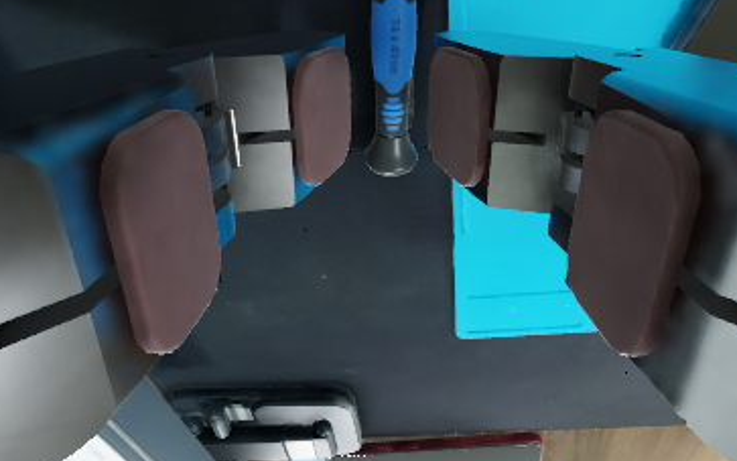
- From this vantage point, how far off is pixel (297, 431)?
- Pixel (297, 431) sits about 328 mm away.
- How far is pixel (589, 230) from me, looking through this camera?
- It's 72 mm away.
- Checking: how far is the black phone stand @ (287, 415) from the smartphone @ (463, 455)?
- 143 mm
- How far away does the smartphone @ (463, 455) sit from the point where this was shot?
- 383 mm from the camera.
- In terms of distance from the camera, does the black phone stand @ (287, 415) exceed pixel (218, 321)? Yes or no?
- Yes.
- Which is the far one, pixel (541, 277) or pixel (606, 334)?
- Pixel (541, 277) is the more distant one.
